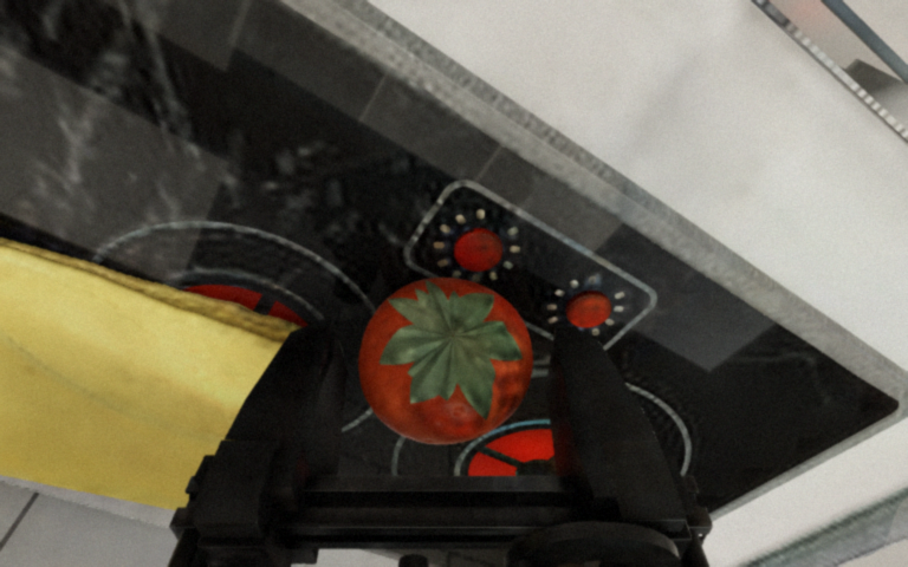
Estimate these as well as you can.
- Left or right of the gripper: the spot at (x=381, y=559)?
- left
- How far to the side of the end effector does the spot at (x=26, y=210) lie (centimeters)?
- left 10.1cm
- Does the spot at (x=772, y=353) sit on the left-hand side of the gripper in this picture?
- no
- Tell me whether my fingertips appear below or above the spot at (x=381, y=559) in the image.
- above
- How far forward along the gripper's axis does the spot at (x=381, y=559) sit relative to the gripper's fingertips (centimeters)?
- about 2.0cm
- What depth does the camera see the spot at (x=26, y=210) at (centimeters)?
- about 12.6cm
